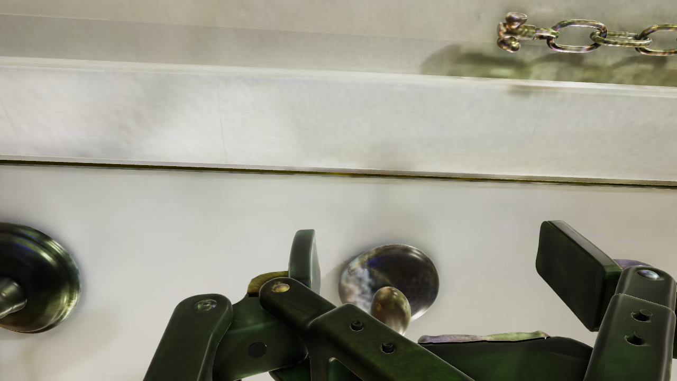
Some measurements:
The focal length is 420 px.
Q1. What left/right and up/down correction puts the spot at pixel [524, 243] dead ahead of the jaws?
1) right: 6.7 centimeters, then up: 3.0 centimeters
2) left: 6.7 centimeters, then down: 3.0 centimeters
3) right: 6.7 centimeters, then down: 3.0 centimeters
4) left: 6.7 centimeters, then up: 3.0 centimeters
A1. 3)

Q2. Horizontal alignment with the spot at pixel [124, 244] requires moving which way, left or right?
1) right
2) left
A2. 2)

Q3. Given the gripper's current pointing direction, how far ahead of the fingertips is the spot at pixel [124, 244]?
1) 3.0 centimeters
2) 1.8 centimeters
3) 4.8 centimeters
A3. 3)

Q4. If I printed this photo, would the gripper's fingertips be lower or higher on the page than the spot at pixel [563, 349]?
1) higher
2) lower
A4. 1)

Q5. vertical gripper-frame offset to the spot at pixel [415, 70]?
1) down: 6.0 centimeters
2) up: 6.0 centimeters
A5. 2)

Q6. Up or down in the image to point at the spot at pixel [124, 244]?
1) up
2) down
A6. 2)

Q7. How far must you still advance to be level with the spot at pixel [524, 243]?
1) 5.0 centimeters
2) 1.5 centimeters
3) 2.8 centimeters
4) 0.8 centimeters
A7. 1)

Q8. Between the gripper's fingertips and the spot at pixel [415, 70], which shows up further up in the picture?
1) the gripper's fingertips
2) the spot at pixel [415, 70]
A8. 2)

